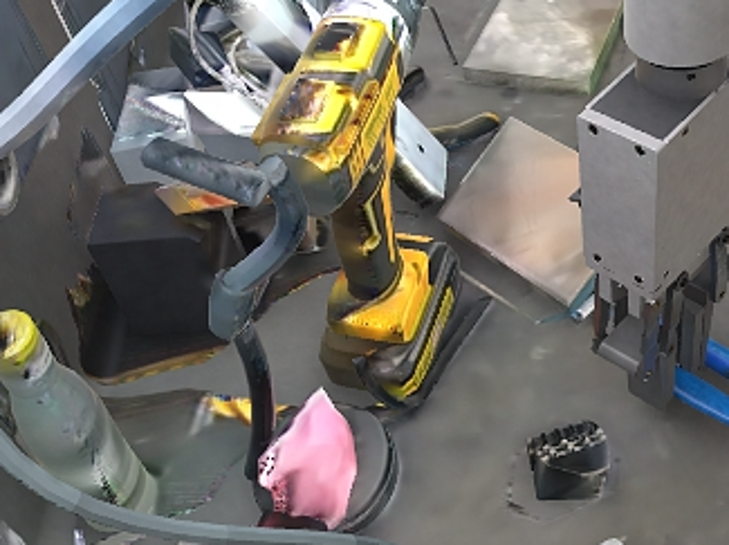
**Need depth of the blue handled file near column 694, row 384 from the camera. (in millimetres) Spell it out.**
six hundred sixteen millimetres

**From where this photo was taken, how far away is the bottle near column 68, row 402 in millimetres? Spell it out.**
five hundred sixty-four millimetres

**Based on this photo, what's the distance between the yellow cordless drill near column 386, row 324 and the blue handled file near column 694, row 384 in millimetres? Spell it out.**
one hundred seventy-eight millimetres

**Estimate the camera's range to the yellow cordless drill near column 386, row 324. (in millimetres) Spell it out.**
six hundred fifty-three millimetres

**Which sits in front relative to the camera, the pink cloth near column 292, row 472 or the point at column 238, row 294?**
the point at column 238, row 294

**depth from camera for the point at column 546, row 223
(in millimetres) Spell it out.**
seven hundred thirteen millimetres

